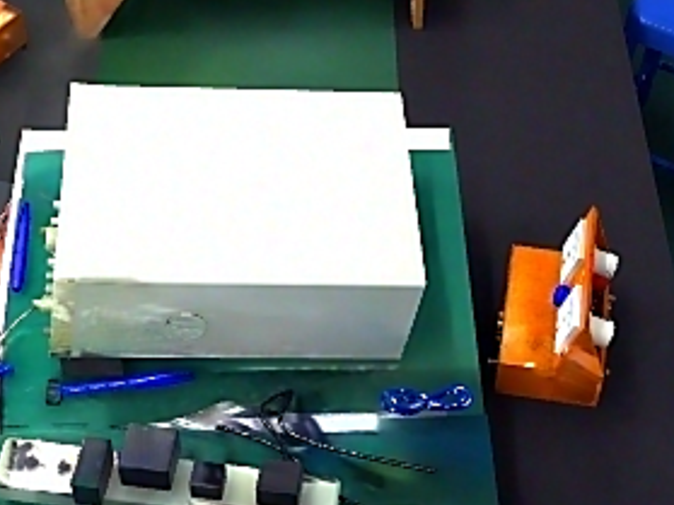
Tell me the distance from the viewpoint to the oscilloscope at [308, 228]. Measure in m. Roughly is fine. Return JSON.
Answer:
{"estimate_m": 1.6}
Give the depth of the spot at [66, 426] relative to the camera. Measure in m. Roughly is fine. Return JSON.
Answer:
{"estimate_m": 1.7}
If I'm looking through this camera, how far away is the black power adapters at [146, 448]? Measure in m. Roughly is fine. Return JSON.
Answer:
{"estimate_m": 1.5}
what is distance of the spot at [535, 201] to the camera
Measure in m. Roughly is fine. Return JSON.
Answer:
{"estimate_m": 2.1}
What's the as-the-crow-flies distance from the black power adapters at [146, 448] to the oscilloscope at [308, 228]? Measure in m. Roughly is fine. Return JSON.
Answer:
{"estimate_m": 0.3}
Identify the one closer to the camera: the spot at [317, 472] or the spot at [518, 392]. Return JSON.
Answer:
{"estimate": "spot at [317, 472]"}
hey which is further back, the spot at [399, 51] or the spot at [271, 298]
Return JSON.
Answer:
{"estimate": "spot at [399, 51]"}
